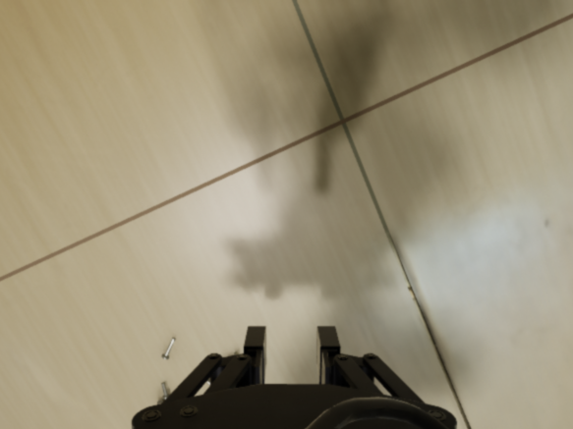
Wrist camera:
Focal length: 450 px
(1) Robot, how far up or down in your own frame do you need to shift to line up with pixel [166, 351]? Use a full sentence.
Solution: In the wrist camera image, the vertical offset of pixel [166, 351] from the gripper's pointing line is 31mm down.
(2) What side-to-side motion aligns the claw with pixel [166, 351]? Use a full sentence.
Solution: Compared with the fingertips, pixel [166, 351] sits off to the side by 71mm to the left.
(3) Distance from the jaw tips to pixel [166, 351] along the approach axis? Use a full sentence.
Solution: Measured along the approach axis, the fingertips are short of pixel [166, 351] by 55mm.
